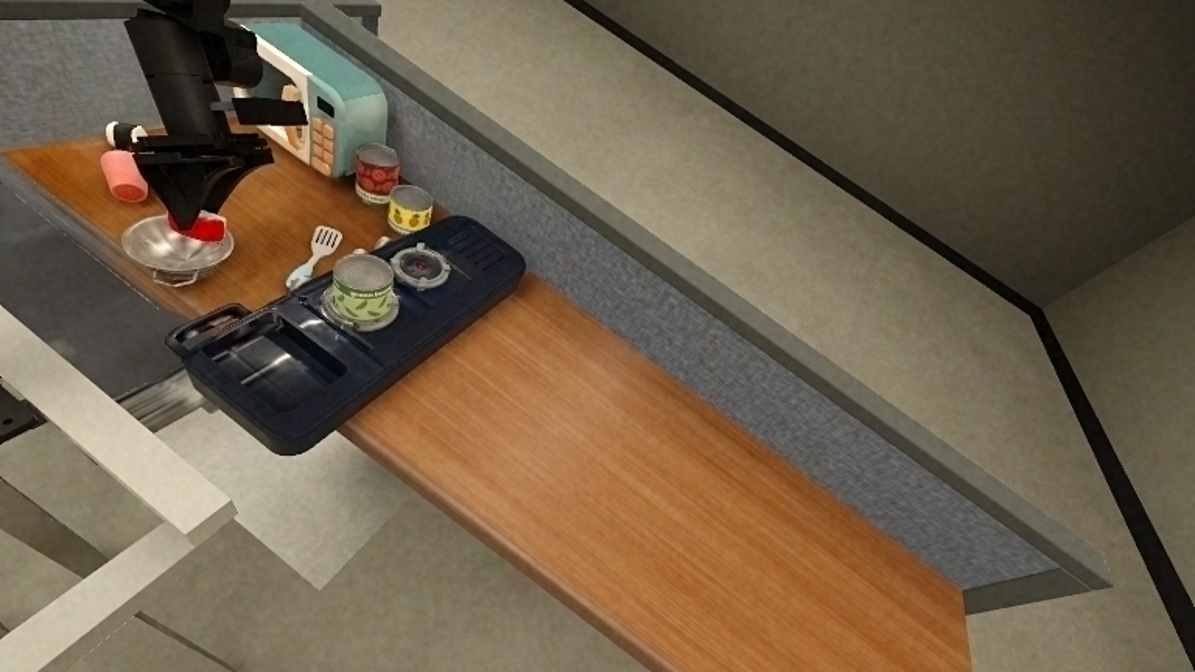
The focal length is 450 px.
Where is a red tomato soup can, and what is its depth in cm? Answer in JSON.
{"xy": [369, 178], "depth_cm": 70.9}
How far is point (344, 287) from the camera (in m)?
0.510
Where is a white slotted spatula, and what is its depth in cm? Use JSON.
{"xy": [316, 252], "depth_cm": 64.2}
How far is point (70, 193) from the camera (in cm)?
55.7
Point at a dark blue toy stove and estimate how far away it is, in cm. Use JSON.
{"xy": [249, 372], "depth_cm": 49.4}
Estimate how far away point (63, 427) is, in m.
0.414
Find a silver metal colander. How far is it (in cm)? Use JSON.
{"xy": [165, 254], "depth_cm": 54.8}
